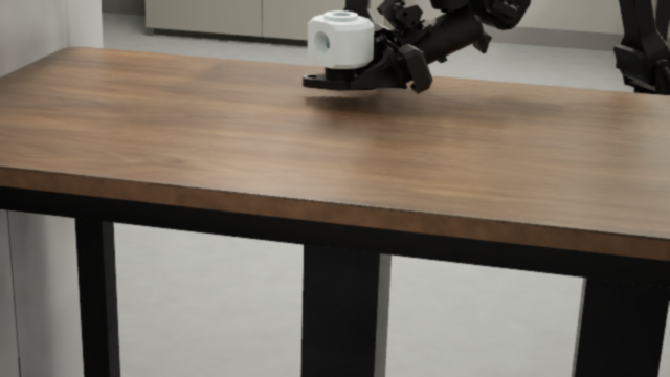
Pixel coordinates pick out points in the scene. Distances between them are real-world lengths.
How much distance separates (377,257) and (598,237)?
82.4cm

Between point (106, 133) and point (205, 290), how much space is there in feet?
4.355

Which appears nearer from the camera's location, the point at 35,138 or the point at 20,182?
the point at 20,182

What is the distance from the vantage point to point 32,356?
184.0 cm

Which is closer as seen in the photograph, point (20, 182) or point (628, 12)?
point (20, 182)

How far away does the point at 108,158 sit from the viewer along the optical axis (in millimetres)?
1278

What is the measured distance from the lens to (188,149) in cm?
132.0

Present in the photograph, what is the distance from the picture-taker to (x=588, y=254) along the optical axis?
1.168 m

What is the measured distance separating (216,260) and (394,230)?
1.671 m

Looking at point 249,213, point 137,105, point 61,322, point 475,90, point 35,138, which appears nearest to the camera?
point 249,213

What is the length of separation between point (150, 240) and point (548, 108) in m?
1.637

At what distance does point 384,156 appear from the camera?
4.319 feet

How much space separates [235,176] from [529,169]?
1.158 ft

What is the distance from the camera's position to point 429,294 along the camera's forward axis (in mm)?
2673

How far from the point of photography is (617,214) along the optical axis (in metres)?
1.156

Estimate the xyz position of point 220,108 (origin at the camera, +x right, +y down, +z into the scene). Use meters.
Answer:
(-0.160, -0.112, 1.493)

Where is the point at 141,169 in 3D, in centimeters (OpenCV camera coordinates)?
(-22.5, -2.3, 124.6)

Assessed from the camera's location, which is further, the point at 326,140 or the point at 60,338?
the point at 60,338

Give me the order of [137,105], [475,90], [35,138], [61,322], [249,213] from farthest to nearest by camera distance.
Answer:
[61,322]
[475,90]
[137,105]
[35,138]
[249,213]

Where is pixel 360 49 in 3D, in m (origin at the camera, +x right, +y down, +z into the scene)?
(0.036, -0.193, 1.495)

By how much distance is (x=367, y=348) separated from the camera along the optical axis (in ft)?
6.479

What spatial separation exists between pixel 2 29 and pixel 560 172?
875 mm

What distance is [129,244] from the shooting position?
9.545ft
